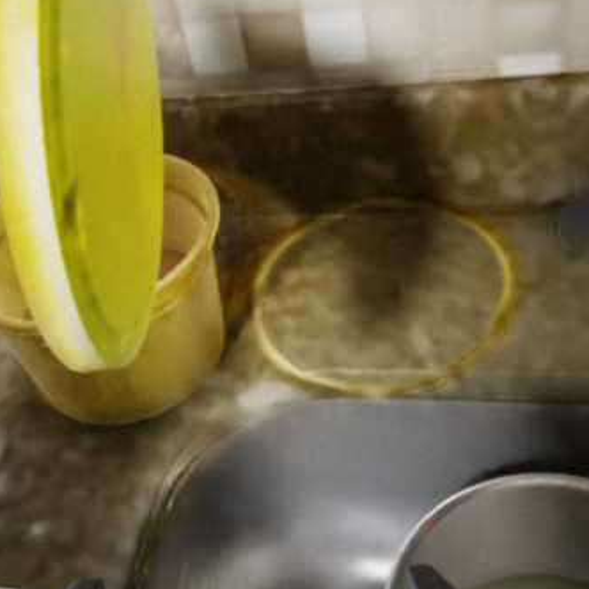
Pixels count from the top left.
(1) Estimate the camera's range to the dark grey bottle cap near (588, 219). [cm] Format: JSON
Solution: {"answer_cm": 41.0}
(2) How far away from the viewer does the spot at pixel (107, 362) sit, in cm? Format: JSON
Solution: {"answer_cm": 18.6}
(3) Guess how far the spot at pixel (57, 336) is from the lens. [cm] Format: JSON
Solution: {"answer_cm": 17.0}
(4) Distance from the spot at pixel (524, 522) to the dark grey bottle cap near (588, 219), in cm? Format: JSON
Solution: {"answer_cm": 14.3}
